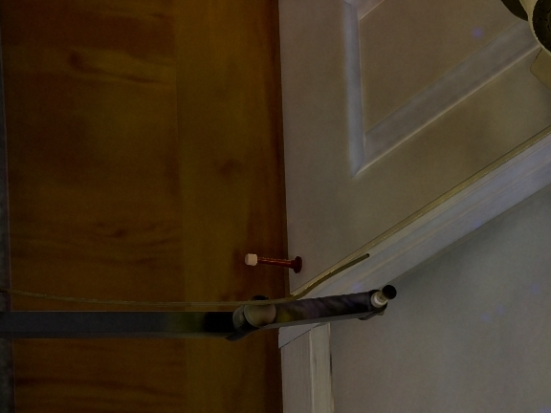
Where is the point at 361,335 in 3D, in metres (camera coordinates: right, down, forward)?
(0.111, 0.166, 3.470)

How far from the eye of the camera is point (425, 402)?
3289 mm

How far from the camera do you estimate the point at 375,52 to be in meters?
3.513

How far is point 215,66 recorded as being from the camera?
12.365 feet

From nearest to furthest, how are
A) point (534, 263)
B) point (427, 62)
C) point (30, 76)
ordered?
point (534, 263), point (427, 62), point (30, 76)

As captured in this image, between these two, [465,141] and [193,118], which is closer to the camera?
[465,141]

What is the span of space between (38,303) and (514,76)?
767 mm

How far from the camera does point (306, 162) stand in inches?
145.09

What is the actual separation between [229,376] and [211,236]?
7.76 inches

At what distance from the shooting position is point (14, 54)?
3645 millimetres

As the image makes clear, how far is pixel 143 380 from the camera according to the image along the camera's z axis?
140.94 inches

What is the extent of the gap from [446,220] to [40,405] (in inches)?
24.31

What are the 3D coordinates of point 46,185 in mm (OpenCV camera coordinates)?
(-308, -28, 3606)

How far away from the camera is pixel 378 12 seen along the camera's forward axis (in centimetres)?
351.7

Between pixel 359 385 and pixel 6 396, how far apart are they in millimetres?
458

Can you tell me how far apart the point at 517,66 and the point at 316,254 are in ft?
1.893

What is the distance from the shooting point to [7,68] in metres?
3.634

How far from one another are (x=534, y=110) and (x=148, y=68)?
786 millimetres

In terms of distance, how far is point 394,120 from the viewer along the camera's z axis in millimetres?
3453

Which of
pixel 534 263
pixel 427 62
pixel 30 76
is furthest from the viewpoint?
pixel 30 76

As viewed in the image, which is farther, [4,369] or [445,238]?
[4,369]

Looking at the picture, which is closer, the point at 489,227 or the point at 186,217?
the point at 489,227

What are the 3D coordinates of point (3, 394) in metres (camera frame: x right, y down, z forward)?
(-0.353, 0.244, 3.485)
